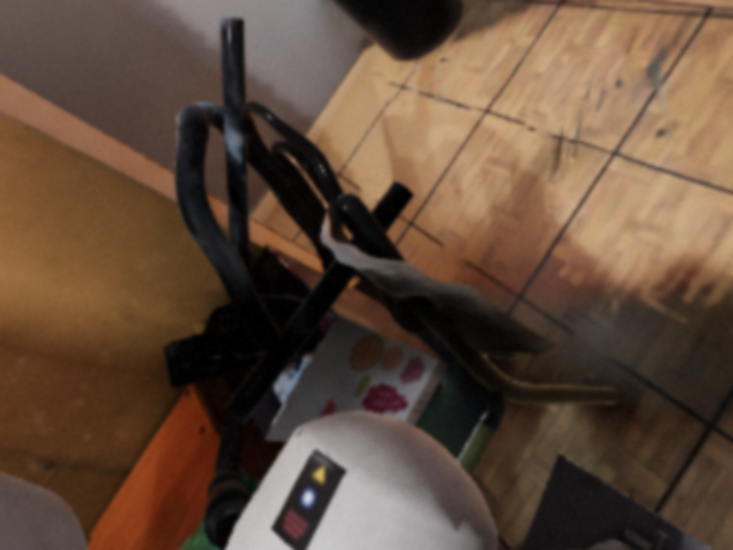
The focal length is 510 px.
Input: the spot at pixel (386, 277) vs the black extension tube seen at (333, 277), which is further away
Output: the black extension tube seen at (333, 277)
Input: please estimate depth for the vacuum hose seen at (188, 183)
Output: 0.594 m
Input: Give the depth of the spot at pixel (414, 366) relative to the camera.
Output: 0.821 m
Input: From the camera's point of view, is the thin wrinkled cloth seen at (460, 298) or the chair seen at (473, 398) farther away?
Output: the chair
Input: The spot at pixel (255, 433) and the spot at pixel (427, 388): which of them is farther from the lens?
Output: the spot at pixel (255, 433)
Input: Is the spot at pixel (629, 529) more distant from the camera than 0.9 m?
Output: no
